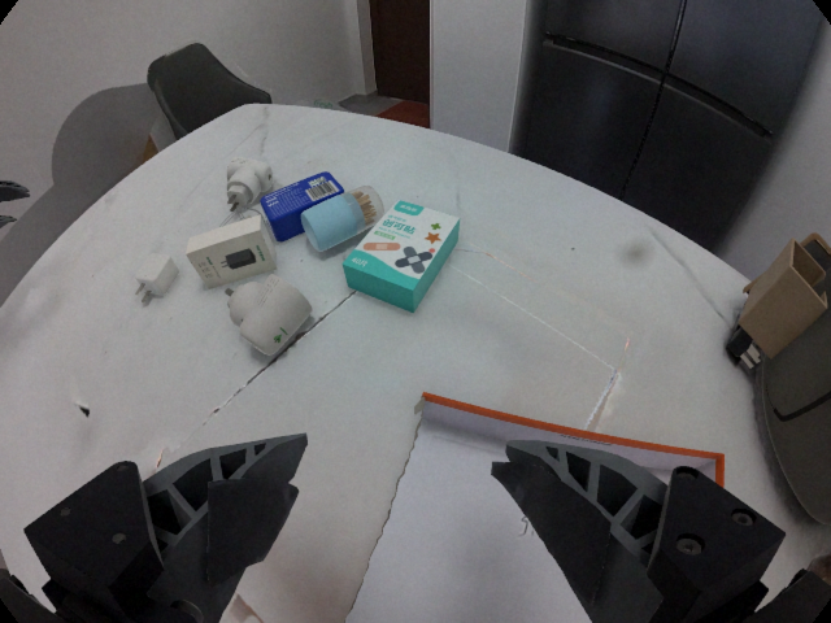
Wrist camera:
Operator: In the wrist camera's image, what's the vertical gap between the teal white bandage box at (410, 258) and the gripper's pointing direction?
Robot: up: 3.0 in
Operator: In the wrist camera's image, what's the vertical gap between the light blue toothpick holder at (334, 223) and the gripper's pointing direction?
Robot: up: 4.3 in
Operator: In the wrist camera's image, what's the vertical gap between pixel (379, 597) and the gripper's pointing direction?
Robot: down: 5.1 in
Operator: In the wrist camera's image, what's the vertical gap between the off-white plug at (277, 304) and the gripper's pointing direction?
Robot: up: 1.7 in
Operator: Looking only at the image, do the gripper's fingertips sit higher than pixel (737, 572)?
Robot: yes
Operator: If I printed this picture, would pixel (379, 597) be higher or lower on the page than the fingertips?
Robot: lower
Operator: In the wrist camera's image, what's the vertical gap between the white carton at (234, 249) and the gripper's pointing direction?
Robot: up: 3.5 in
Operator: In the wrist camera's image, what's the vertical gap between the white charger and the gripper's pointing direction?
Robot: up: 2.8 in
